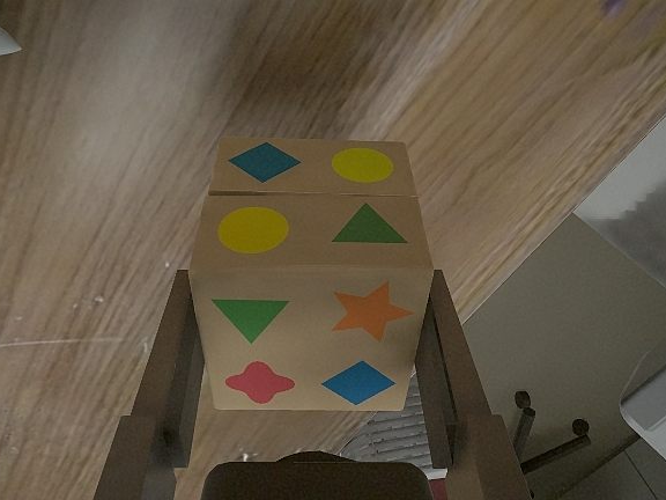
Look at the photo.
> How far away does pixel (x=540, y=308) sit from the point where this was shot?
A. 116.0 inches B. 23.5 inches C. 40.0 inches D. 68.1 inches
D
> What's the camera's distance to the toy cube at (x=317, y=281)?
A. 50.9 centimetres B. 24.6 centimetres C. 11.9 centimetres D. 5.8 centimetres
C
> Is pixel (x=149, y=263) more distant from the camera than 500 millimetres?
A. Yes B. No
B
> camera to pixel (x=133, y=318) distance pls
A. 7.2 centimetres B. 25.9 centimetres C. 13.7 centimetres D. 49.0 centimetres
B
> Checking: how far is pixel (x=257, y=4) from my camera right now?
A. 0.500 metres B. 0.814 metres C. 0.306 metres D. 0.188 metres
D
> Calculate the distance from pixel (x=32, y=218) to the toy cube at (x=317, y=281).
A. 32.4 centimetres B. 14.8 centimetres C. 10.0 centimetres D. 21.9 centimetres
B
